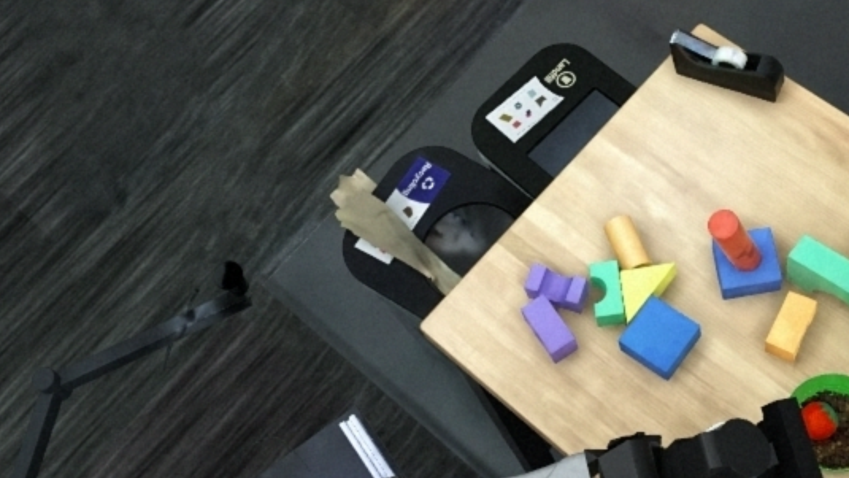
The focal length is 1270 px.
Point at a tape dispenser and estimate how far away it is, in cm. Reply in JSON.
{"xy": [691, 51], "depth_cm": 175.7}
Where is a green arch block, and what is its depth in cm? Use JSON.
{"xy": [611, 278], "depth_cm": 164.7}
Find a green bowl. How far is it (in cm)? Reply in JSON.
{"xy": [845, 381], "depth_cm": 153.7}
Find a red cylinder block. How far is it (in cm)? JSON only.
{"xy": [732, 245], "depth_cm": 152.3}
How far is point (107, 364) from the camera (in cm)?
154.8
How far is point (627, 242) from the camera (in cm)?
166.4
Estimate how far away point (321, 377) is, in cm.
277.5
